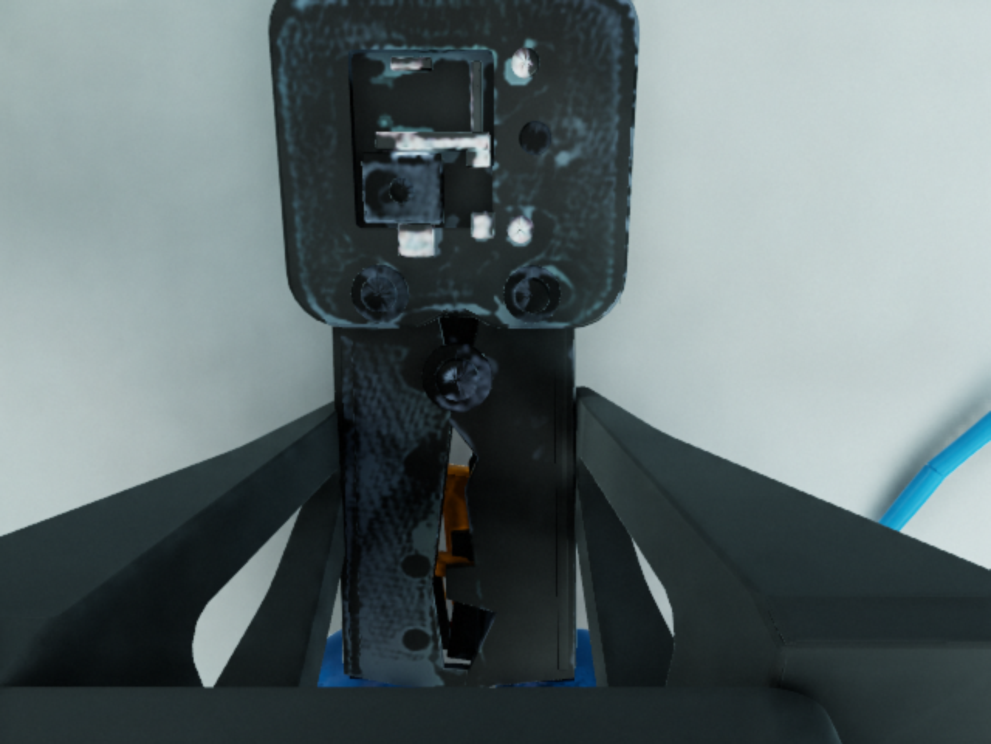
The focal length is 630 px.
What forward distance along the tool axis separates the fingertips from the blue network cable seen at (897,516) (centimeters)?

1.7 centimeters in the pointing direction.

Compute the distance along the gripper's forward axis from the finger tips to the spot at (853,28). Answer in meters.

Estimated 0.054 meters.

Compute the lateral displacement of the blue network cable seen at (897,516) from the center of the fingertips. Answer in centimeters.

Roughly 10.5 centimeters to the right for the blue network cable seen at (897,516).

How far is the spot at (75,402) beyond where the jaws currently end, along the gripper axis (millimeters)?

33 millimeters in the pointing direction.

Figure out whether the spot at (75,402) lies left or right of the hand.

Left for the spot at (75,402).

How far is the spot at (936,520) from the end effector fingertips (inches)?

Around 5.1 inches, I'd say.

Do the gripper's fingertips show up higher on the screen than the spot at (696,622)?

Yes.

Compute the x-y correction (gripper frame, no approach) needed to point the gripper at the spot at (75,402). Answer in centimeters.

In gripper coordinates, pointing the fingers straight at the spot at (75,402) calls for a shift of 9.8 centimeters to the left and 1.7 centimeters down.

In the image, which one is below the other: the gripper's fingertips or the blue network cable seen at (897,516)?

The blue network cable seen at (897,516) appears below the gripper's fingertips in the image.

